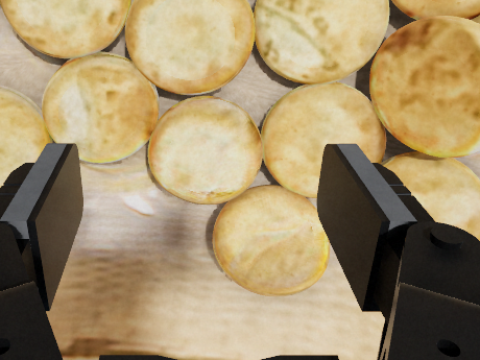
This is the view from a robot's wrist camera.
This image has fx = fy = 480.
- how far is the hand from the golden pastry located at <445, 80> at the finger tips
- About 262 millimetres.
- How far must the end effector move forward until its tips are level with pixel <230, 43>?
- That'd be 244 millimetres.
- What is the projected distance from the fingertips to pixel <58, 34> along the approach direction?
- About 245 millimetres, forward only.
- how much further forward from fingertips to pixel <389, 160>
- Around 236 millimetres forward.
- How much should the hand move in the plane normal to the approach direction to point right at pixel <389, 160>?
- It's 162 millimetres right and 116 millimetres down in the gripper's frame.
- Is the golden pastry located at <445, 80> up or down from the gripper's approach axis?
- You'd move down.
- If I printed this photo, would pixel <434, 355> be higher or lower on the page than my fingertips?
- Pixel <434, 355> is lower in the photo.
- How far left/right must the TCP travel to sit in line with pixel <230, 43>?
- Maybe 30 millimetres right.
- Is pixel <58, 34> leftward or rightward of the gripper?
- That's left.
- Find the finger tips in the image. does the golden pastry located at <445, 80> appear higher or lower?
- The golden pastry located at <445, 80> is higher in the image.
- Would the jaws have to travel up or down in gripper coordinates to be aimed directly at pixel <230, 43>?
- For pointing at pixel <230, 43>, the required vertical shift in the end effector's frame is down.
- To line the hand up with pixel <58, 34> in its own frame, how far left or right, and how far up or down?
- In the gripper's frame, pointing the fingers straight at pixel <58, 34> calls for a shift of 95 millimetres left and 18 millimetres down.
